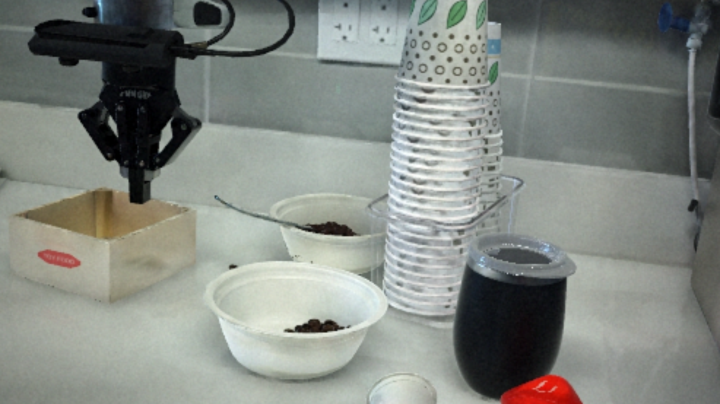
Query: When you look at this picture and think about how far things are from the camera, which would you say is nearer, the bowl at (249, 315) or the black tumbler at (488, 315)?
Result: black tumbler
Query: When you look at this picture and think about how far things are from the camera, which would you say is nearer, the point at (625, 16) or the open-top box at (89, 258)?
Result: open-top box at (89, 258)
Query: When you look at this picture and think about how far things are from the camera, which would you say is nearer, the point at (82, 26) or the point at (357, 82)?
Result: point at (82, 26)
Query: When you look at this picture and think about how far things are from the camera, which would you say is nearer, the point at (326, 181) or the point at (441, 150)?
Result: point at (441, 150)
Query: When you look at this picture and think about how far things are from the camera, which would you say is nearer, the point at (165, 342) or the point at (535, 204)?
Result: point at (165, 342)
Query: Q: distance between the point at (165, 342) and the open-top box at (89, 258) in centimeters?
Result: 12.6
